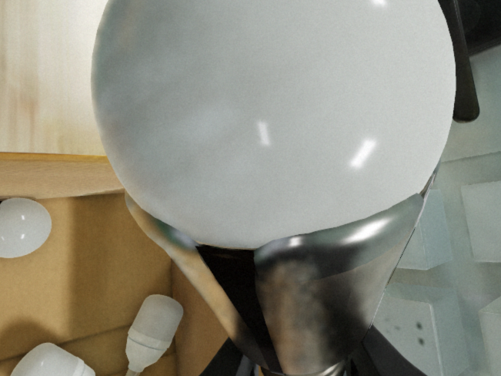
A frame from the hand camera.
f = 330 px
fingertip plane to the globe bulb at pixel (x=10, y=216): 19.3 cm
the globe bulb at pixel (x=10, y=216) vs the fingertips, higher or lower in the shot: Higher
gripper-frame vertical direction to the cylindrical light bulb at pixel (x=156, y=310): Down
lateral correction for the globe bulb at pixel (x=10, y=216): Left
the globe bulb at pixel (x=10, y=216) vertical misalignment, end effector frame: Down 6.5 cm
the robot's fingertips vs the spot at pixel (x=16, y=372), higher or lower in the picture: Higher
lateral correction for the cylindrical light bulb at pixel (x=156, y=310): Left
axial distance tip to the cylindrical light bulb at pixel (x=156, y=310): 22.5 cm
